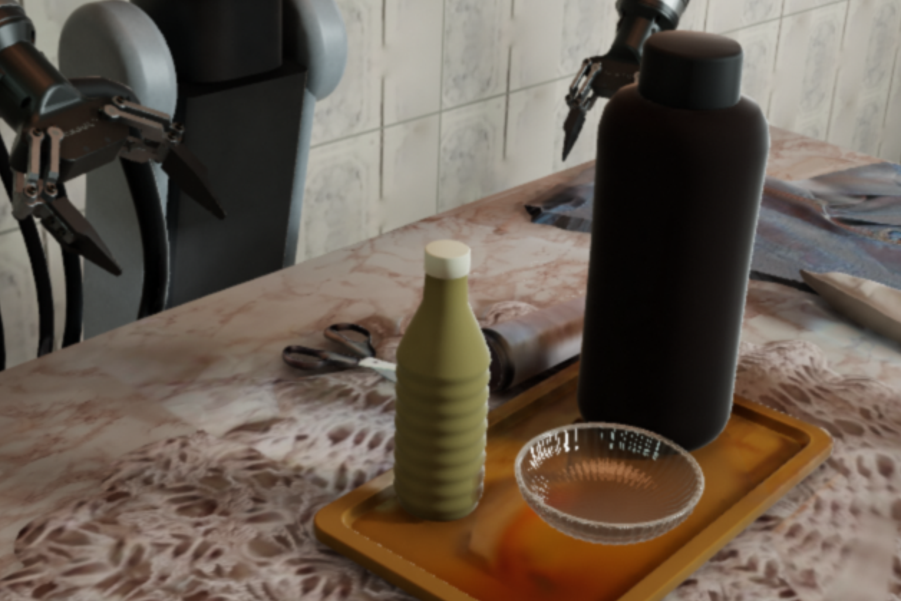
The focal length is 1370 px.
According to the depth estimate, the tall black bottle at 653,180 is 34.5 in from the camera.
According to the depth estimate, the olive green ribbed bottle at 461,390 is 33.1 in from the camera.
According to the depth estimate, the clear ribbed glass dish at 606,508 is 35.5 in from the camera.
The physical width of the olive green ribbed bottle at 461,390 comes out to 2.3 in.
